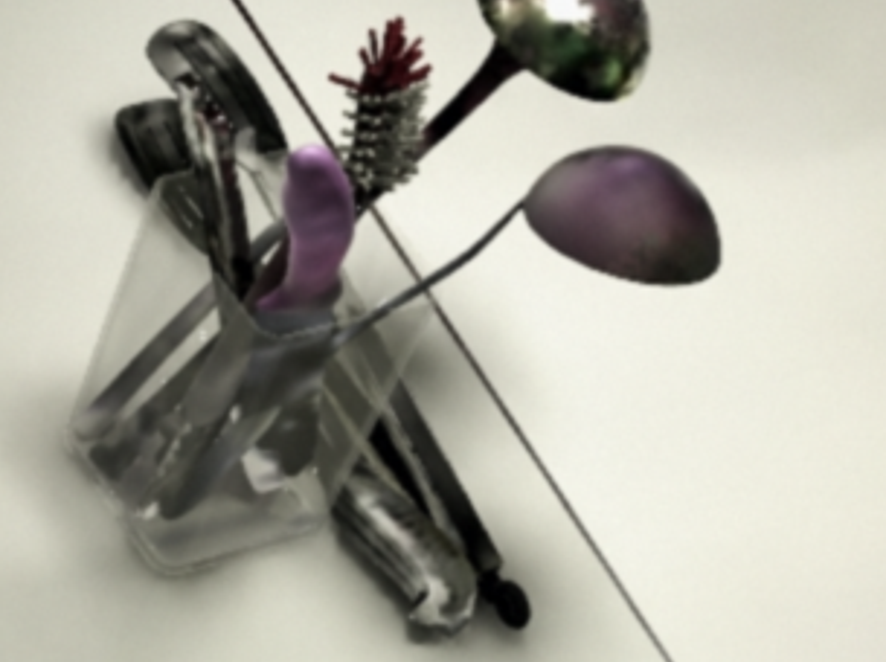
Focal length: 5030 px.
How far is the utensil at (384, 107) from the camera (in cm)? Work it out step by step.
True size ≈ 7.1 cm
Edges: (376, 32), (393, 191)
Apparent size = √((393 − 376)² + (191 − 32)²) = 160 px
Distance = focal length × true size ÷ apparent size = 5030 × 7.1 ÷ 160 = 223.2 cm
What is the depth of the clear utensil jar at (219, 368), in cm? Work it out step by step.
True size ≈ 13.0 cm
Edges: (102, 326), (374, 424)
Apparent size = √((374 − 102)² + (424 − 326)²) = 289 px
Distance = focal length × true size ÷ apparent size = 5030 × 13.0 ÷ 289 = 226.3 cm
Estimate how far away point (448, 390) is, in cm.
242.3
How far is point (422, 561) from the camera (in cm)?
228.8
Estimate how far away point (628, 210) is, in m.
2.149
